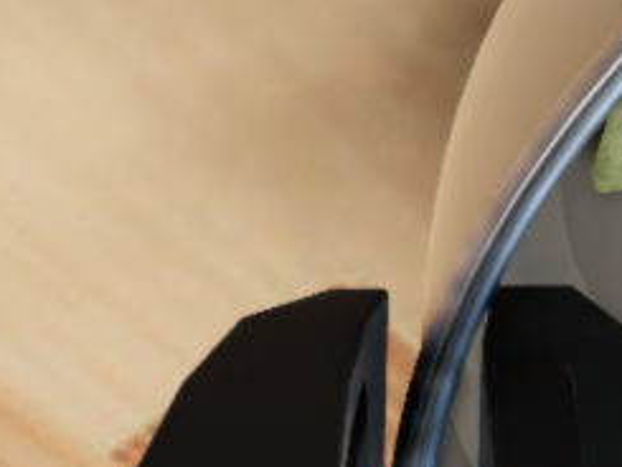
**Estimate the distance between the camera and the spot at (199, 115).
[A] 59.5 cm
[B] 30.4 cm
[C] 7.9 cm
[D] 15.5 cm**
[D]

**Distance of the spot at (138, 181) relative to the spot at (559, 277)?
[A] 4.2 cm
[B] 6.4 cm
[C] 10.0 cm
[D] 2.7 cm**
[A]

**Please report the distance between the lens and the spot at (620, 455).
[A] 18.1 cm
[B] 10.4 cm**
[B]

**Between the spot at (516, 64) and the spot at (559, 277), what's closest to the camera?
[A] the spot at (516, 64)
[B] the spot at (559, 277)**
[A]

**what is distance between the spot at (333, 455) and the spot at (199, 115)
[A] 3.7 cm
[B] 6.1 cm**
[B]

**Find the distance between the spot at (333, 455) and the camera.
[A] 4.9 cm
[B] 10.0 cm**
[B]

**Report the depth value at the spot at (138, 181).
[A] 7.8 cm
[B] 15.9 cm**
[B]

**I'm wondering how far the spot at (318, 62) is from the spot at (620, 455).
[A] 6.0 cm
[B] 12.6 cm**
[A]

